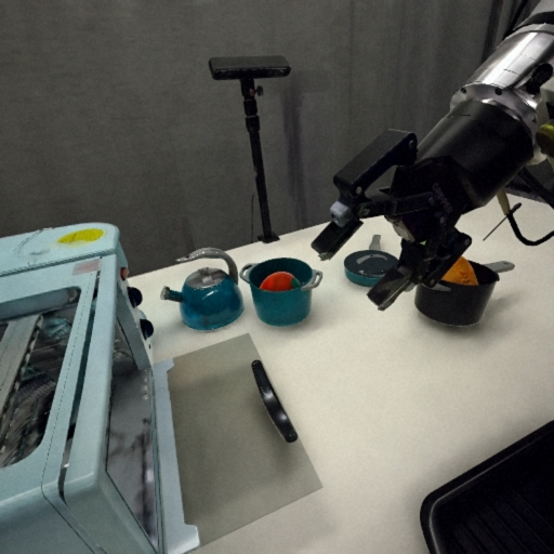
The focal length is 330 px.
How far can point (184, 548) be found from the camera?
28.7cm

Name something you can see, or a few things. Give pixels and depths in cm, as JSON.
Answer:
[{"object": "black saucepan", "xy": [443, 310], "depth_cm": 52.3}, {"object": "kitchenware", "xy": [202, 278], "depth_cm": 59.3}, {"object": "teal kettle", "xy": [193, 312], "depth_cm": 59.1}, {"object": "teal pot", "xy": [277, 314], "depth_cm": 56.9}]

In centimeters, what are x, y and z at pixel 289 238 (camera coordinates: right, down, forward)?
(3.3, -10.3, 89.3)

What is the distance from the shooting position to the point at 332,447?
15.77 inches

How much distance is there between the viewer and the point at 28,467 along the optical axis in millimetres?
195

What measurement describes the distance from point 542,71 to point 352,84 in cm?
135.3

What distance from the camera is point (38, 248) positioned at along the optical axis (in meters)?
0.46

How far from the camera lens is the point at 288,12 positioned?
1143 millimetres

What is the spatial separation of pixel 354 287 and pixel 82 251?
0.48 meters

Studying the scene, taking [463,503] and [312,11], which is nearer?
[463,503]

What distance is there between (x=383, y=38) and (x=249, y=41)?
1.902ft

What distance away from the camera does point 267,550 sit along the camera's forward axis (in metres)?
0.32

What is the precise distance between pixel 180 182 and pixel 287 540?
108.9cm

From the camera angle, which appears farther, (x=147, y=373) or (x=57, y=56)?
(x=57, y=56)

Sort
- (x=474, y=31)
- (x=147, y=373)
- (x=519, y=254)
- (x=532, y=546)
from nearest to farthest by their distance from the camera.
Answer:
(x=532, y=546) < (x=147, y=373) < (x=519, y=254) < (x=474, y=31)

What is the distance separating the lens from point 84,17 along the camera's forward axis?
89.5 cm

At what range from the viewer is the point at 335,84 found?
1.31 m

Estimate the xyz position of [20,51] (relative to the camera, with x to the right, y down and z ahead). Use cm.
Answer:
(-65.8, -57.7, 85.4)
